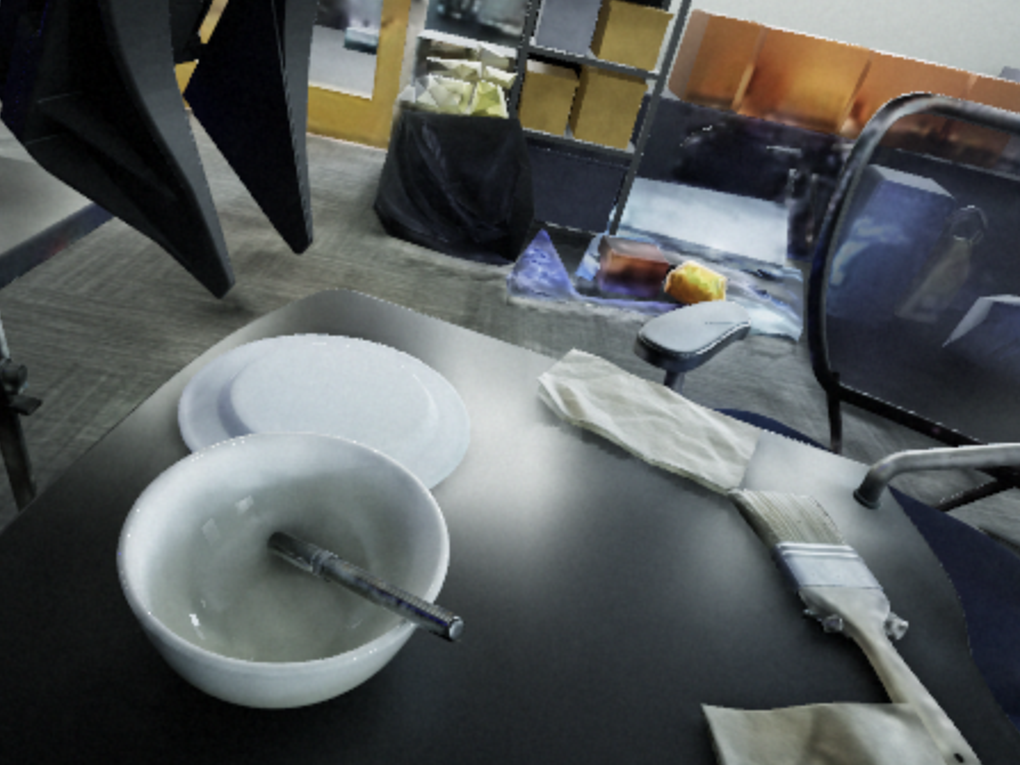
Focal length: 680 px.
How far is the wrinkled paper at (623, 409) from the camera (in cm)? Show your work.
Actual span ≈ 16.5 cm
Edge pixels: (543, 374), (748, 465)
Span in pixels = √((748 - 543)² + (465 - 374)²) = 224 px
Depth = focal length × actual span / span in pixels = 680 × 16.5 / 224 = 50.1 cm
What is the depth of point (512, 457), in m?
0.461
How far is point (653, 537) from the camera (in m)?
0.421
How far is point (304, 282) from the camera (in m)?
2.143
